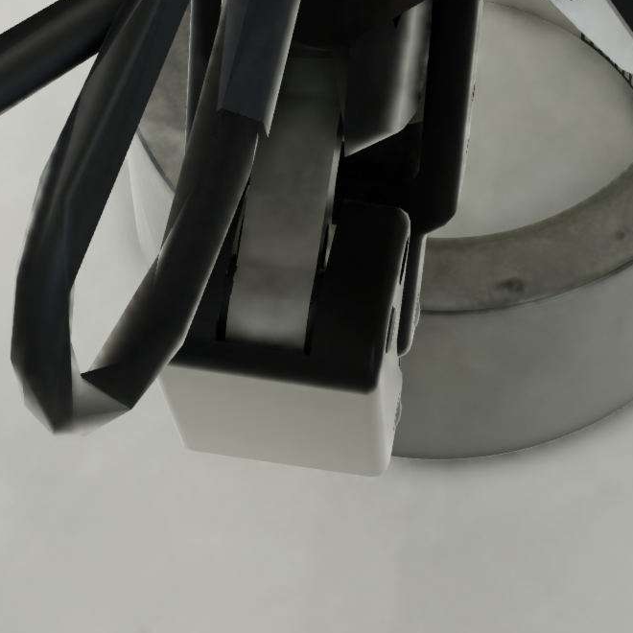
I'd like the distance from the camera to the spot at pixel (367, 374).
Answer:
38.1 centimeters
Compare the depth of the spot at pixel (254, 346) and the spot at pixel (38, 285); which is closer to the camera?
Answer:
the spot at pixel (38, 285)
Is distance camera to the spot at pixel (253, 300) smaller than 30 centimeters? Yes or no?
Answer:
no
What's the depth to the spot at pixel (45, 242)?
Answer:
27.4 centimeters
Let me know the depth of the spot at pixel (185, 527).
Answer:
53.8 centimeters
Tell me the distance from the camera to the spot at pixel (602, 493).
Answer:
54.0 centimeters
